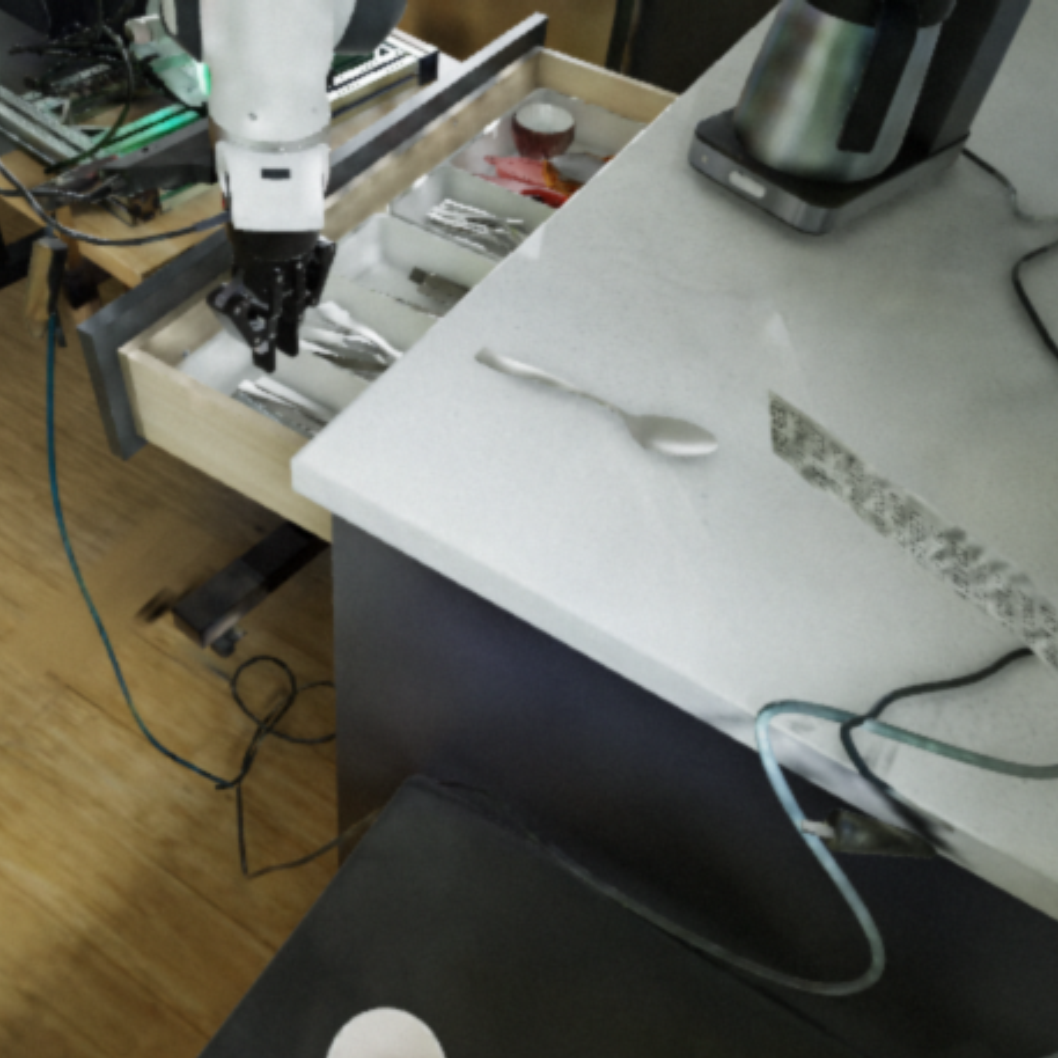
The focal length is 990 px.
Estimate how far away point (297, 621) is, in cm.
171.8
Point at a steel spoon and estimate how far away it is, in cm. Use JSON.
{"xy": [654, 431], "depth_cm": 75.0}
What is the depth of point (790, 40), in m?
0.861
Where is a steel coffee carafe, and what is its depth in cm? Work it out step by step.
Position in the image: (871, 75)
Edges: (761, 45), (914, 104)
Span in pixels = sqrt((914 - 761)^2 + (104 - 45)^2) = 164 px
True span: about 14.5 cm
Distance from the camera = focal length * true span / span in pixels = 990 * 14.5 / 164 = 87.5 cm
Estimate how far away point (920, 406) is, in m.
0.794
